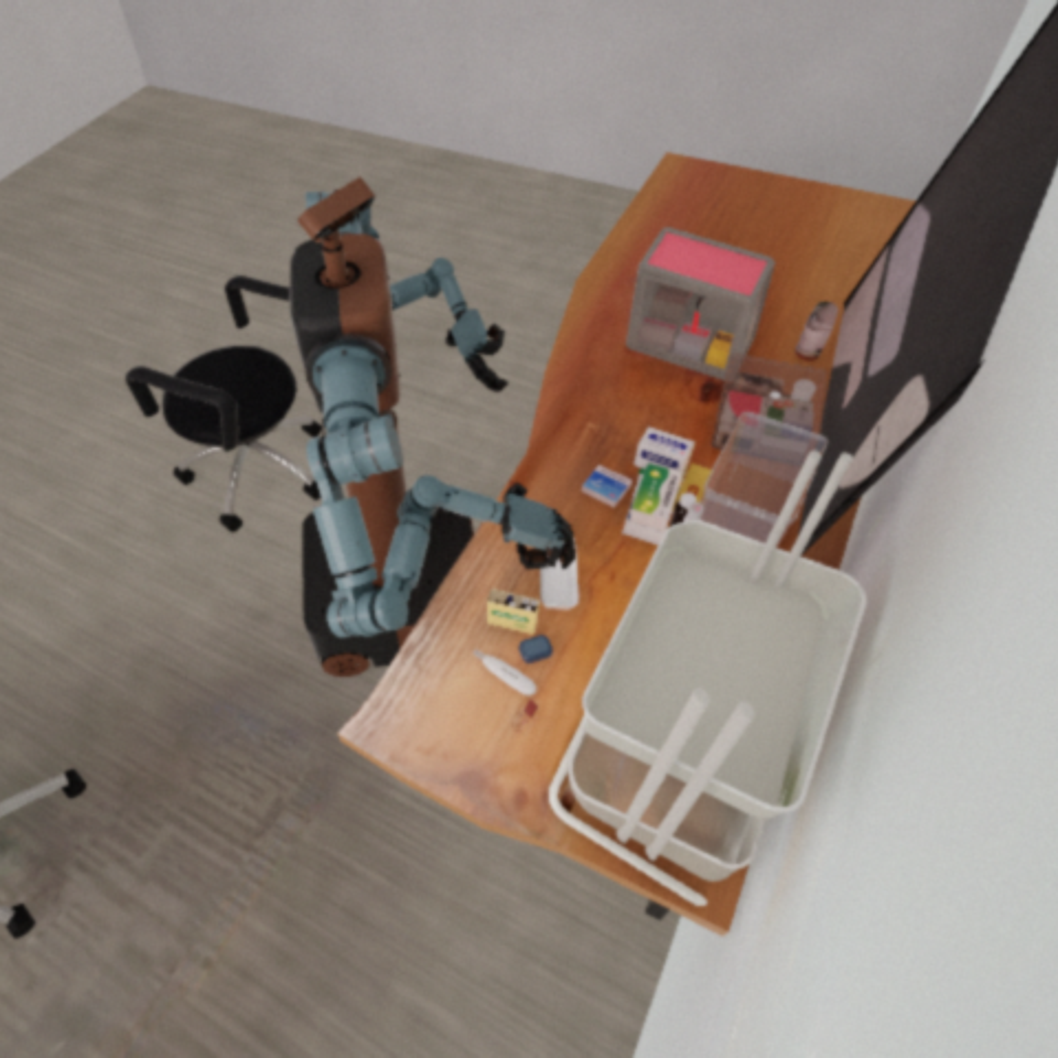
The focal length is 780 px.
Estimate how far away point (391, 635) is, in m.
2.21
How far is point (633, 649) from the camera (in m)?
1.22
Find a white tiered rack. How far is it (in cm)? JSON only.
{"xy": [693, 682], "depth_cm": 118.2}
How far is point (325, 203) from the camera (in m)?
1.36
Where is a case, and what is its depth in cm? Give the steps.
Pixel: (673, 307)
Endpoints: (678, 365), (715, 240)
Apparent span = sqrt((715 - 678)^2 + (365 - 240)^2) = 130 px
Actual span: about 31.7 cm
Distance = focal length * actual span / apparent span = 780 * 31.7 / 130 = 190.2 cm
